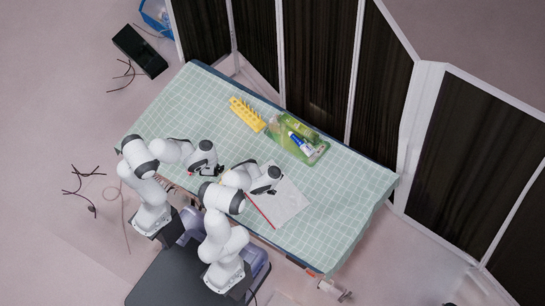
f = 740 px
Pixel [425, 64] lies at roughly 3.1 m from the camera.
Given pixel [238, 7] and pixel [423, 134], the farther one from the lens is pixel [238, 7].
From where the picture was taken, the yellow test tube rack at [253, 124] is about 4.1 m away.
The camera sees the green blister package at [279, 134] at a depth of 4.1 m.
From the lens, pixel [141, 175] is about 3.3 m away.
The z-distance from the camera to pixel [399, 52] is 3.2 m.
The distance of the green blister package at [279, 134] from pixel [425, 64] is about 1.2 m.
Along the camera's viewing axis, pixel [316, 84] is 4.3 m out.
